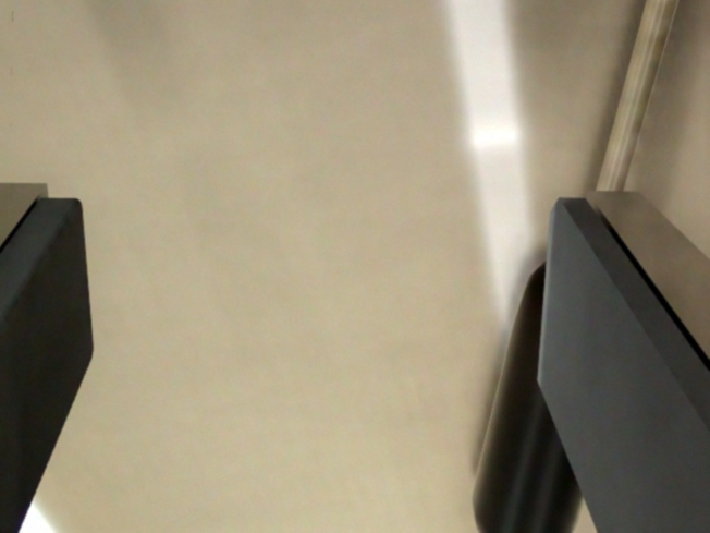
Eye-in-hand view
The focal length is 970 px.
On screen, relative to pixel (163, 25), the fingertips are lower.
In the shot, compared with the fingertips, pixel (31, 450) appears lower.
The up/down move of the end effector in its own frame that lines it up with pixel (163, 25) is 0.014 metres up.
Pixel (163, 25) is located 0.041 metres from the end effector's fingertips.
